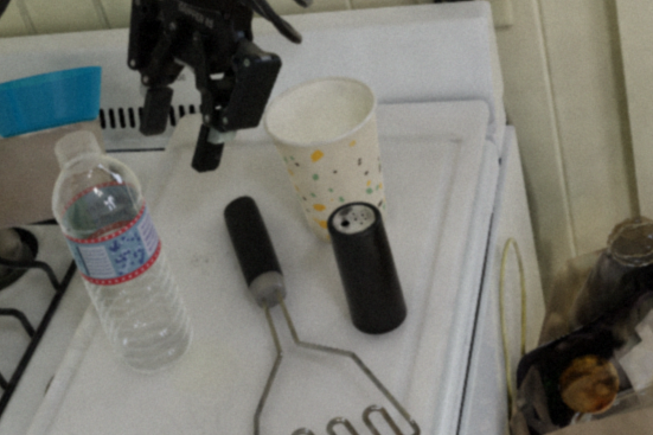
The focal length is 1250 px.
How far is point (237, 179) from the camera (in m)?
1.084
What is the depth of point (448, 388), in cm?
88.6
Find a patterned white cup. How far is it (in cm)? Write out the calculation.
Pixel: (343, 125)
Edge pixels: (287, 173), (377, 139)
Size in pixels = √((377 − 287)² + (173 − 139)²) = 96 px
Physical size ≈ 7.2 cm
Depth = focal length × physical size / size in pixels = 1250 × 7.2 / 96 = 93.8 cm
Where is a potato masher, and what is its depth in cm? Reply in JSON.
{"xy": [258, 274], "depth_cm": 93.2}
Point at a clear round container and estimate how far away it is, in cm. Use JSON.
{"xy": [644, 231], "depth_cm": 107.4}
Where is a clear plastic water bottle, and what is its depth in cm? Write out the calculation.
Pixel: (106, 234)
Edge pixels: (84, 282), (163, 249)
Size in pixels = √((163 − 84)² + (282 − 249)²) = 86 px
Physical size ≈ 6.1 cm
Depth = focal length × physical size / size in pixels = 1250 × 6.1 / 86 = 88.7 cm
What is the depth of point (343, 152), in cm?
91.6
